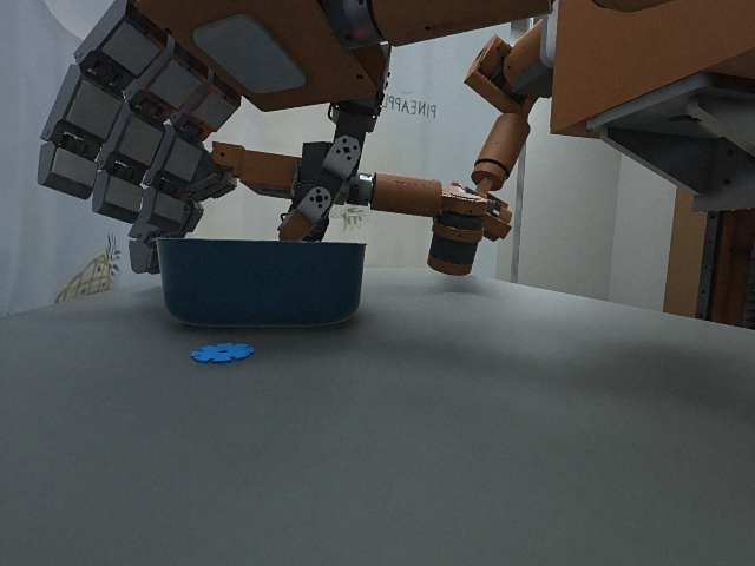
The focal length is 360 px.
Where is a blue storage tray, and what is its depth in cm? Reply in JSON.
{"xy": [230, 265], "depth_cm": 24.5}
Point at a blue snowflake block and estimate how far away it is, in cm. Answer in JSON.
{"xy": [225, 354], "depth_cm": 19.5}
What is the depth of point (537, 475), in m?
0.102
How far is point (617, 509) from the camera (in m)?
0.090
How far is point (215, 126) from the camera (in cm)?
34.7
